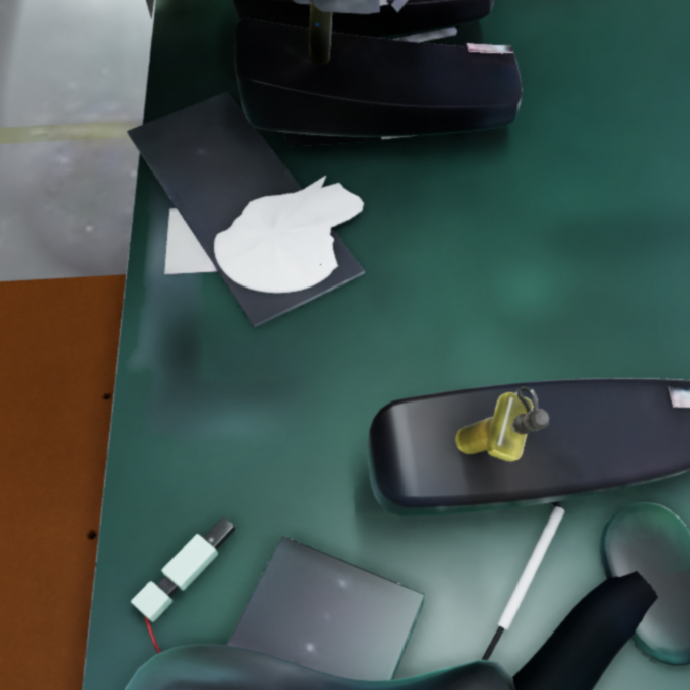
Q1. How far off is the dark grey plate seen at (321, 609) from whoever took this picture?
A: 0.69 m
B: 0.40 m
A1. B

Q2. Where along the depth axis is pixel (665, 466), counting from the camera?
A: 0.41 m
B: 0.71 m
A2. A

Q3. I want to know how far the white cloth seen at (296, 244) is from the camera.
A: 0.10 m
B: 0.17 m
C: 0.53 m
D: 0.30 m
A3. C

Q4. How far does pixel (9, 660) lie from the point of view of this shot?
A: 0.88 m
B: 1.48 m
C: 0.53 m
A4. A

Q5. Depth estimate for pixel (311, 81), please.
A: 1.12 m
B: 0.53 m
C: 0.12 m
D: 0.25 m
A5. B

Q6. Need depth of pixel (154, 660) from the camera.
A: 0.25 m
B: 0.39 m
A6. B

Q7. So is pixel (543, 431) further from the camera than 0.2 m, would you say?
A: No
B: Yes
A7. B

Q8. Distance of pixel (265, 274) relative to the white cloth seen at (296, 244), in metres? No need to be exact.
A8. 0.03 m

